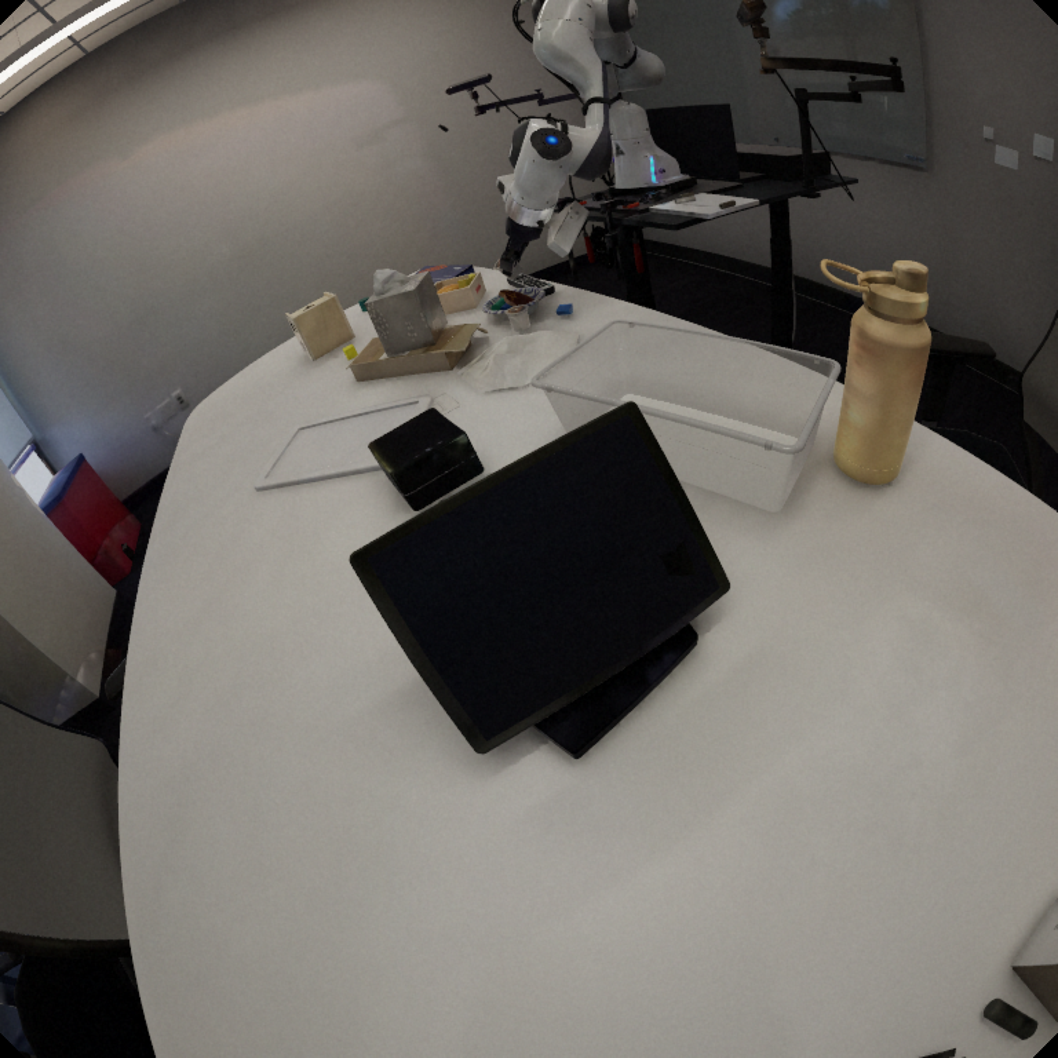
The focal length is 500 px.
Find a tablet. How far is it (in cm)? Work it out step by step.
Position in the image: (533, 553)
Edges: (422, 679), (701, 522)
Span in pixels = √((701 − 422)² + (679 − 522)²) = 320 px
Physical span ≈ 25.7 cm
Depth = focal length × physical span ÷ span in pixels = 500 × 25.7 ÷ 320 = 40.2 cm
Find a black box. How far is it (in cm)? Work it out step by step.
Position in the image: (411, 455)
Edges: (390, 479), (466, 433)
Span in pixels = √((466 − 390)² + (479 − 433)²) = 89 px
Physical span ≈ 11.6 cm
Depth = focal length × physical span ÷ span in pixels = 500 × 11.6 ÷ 89 = 65.2 cm
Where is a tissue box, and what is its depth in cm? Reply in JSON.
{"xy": [404, 323], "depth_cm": 91.9}
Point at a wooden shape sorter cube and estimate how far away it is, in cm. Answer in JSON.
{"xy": [329, 317], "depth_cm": 122.9}
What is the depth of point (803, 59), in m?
0.520
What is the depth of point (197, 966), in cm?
28.3
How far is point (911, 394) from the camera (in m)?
0.405
